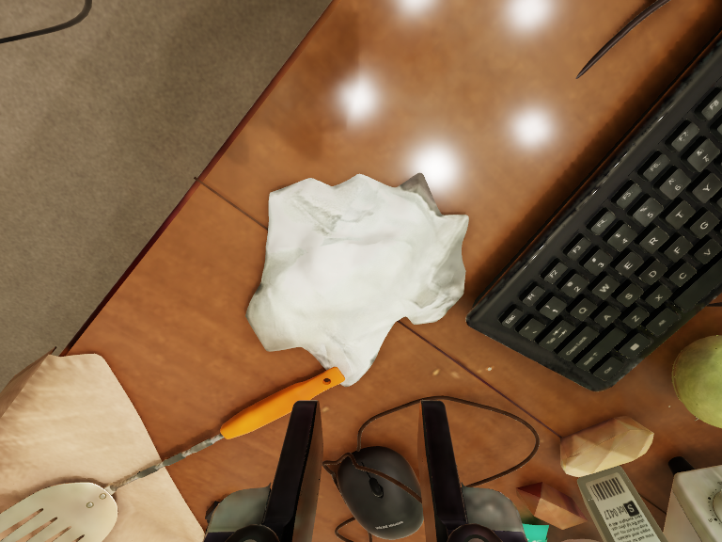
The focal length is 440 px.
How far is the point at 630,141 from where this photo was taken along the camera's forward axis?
0.225 meters

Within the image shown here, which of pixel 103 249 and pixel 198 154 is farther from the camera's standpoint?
pixel 103 249

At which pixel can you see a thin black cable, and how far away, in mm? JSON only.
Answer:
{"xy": [488, 407], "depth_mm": 326}

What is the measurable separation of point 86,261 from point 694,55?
125.4 centimetres

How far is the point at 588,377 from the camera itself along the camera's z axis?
31.1cm

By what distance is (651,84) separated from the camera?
0.762 ft

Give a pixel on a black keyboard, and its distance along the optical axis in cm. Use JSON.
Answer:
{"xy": [665, 185], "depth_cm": 23.3}

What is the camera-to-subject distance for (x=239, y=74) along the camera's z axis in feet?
3.062

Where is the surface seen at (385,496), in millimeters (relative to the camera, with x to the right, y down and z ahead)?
(20, 178, 348)

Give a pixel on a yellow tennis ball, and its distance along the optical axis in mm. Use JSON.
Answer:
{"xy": [708, 386], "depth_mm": 279}

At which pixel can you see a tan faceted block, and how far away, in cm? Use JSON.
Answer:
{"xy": [635, 438], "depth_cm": 33.2}

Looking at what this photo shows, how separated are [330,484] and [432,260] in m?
0.229

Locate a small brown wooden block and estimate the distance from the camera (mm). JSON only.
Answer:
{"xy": [564, 514], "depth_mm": 379}

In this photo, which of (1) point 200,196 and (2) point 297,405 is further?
(1) point 200,196

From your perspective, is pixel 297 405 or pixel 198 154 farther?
pixel 198 154

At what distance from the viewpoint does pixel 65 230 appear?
1091 mm

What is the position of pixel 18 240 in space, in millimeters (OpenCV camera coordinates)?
(-824, -73, 1101)

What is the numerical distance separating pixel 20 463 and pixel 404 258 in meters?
0.338

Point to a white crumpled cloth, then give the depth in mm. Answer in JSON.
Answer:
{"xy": [337, 247], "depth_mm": 265}

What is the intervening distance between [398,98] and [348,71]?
2.9cm

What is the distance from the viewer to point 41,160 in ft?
3.314

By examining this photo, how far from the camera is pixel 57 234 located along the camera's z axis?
3.597 ft

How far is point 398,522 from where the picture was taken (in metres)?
0.355
